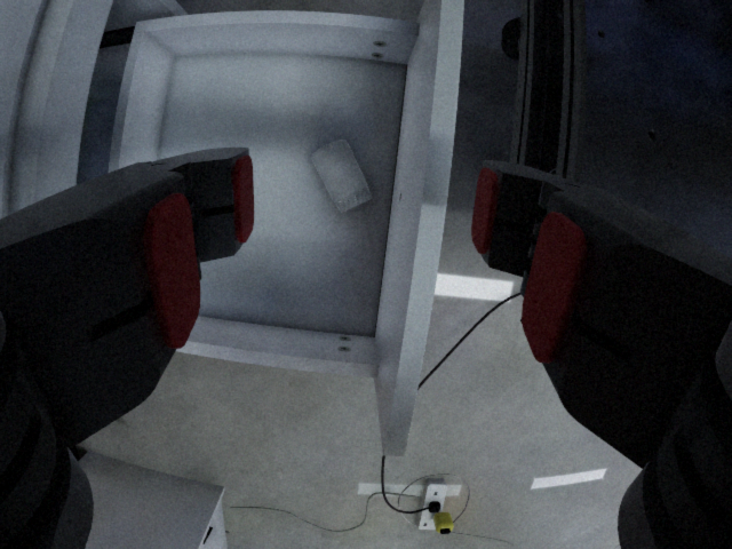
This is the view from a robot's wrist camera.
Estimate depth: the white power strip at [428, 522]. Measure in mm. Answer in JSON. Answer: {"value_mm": 834}
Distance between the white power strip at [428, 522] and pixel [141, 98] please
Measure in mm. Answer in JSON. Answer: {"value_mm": 1082}
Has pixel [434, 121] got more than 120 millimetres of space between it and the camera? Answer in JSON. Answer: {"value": true}
